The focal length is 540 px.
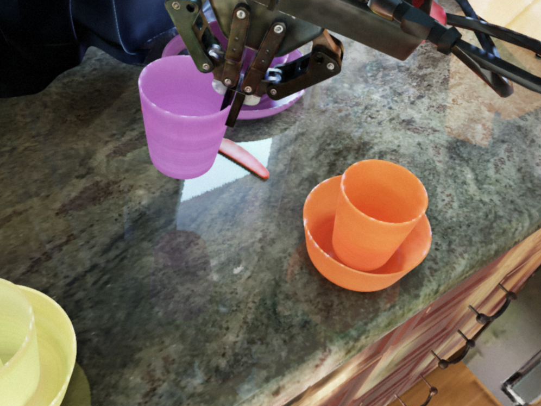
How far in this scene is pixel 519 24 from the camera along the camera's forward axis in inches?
32.90

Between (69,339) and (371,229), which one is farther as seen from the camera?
(371,229)

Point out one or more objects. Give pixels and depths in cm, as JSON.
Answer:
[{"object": "red knife", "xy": [230, 146], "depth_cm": 59.5}, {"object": "orange cup", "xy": [383, 215], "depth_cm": 52.1}]

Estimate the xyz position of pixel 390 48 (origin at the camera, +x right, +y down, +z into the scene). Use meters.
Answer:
(0.058, -0.075, 0.263)

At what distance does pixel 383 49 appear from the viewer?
0.868 ft

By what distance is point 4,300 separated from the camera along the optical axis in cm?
37.0

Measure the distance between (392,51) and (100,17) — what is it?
1.668ft

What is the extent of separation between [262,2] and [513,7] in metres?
0.718

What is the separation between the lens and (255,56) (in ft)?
1.215

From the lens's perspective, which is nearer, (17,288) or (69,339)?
(17,288)

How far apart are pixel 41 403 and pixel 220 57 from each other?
0.925 feet

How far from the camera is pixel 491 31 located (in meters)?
0.267

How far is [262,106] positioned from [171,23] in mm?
175

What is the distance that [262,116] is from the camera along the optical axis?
2.051 feet

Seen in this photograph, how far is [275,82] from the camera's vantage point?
0.391m

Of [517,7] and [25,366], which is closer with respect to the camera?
[25,366]

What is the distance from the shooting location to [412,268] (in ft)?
1.506

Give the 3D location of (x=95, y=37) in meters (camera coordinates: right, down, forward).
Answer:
(-0.222, -0.209, 0.681)
